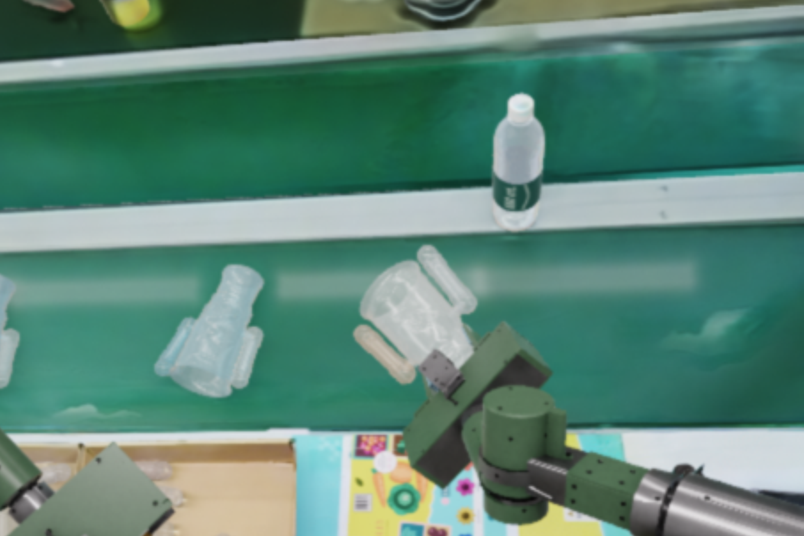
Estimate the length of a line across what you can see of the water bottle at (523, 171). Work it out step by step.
Real span ~ 6.4 cm
Endpoints: (493, 171), (542, 172)
Span in the image = sqrt((542 - 493)**2 + (172 - 171)**2) = 49 px
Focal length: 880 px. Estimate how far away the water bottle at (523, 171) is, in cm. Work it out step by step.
Distance = focal length * real span / span in the image = 880 * 6.4 / 49 = 114.9 cm
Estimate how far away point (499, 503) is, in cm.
67.4
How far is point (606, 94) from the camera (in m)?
1.373
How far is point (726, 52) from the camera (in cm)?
138.1
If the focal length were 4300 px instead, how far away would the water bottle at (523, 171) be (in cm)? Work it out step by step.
Distance = focal length * real span / span in the image = 4300 * 6.4 / 49 = 561.6 cm
